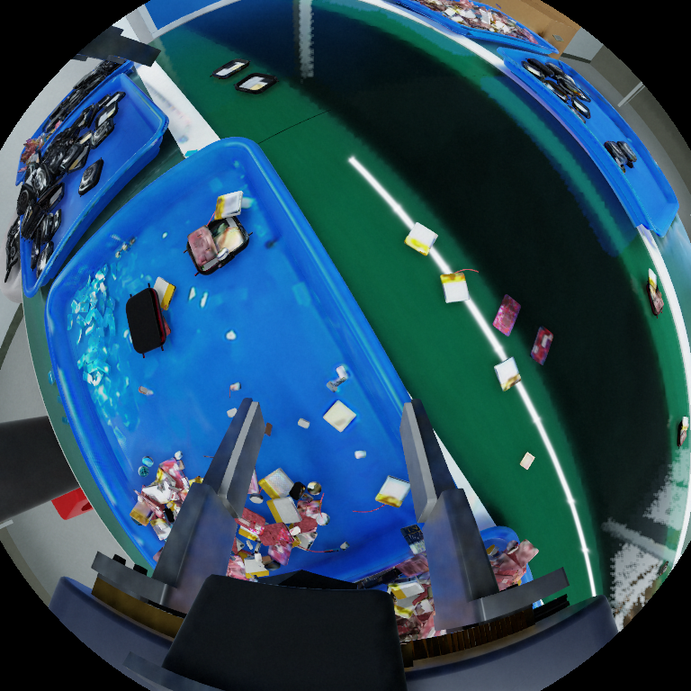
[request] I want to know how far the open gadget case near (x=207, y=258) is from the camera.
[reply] The open gadget case near (x=207, y=258) appears at a camera distance of 0.162 metres.
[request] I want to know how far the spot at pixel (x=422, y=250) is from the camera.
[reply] The spot at pixel (x=422, y=250) appears at a camera distance of 0.178 metres.
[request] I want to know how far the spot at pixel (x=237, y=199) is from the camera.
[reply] The spot at pixel (x=237, y=199) appears at a camera distance of 0.156 metres.
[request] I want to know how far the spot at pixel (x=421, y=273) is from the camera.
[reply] The spot at pixel (x=421, y=273) appears at a camera distance of 0.181 metres.
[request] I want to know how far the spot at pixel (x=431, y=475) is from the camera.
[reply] The spot at pixel (x=431, y=475) appears at a camera distance of 0.079 metres.
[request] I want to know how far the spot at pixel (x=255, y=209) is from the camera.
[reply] The spot at pixel (x=255, y=209) appears at a camera distance of 0.171 metres.
